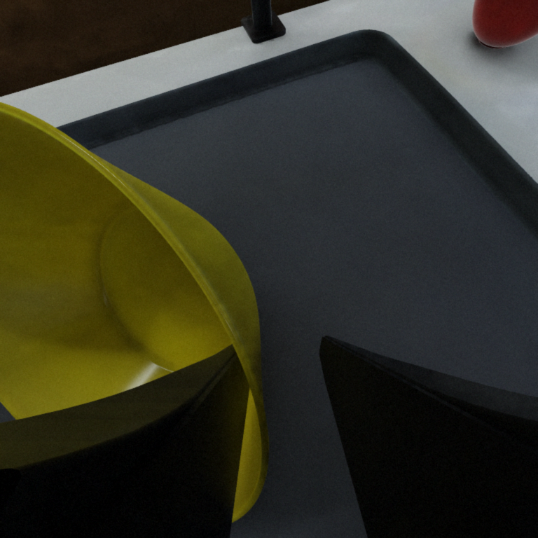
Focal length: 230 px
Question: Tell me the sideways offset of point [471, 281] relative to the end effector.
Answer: Lining my fingers up with point [471, 281] takes a sideways move of 0.148 meters to the right.

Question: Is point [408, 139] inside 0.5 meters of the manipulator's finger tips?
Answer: yes

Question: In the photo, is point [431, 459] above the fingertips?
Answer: No.

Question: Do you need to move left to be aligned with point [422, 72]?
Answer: no

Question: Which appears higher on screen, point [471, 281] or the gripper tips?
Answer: In the picture, point [471, 281] appears higher than the gripper tips.

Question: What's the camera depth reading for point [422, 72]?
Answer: From the viewpoint of this photo, point [422, 72] is 0.222 meters away.

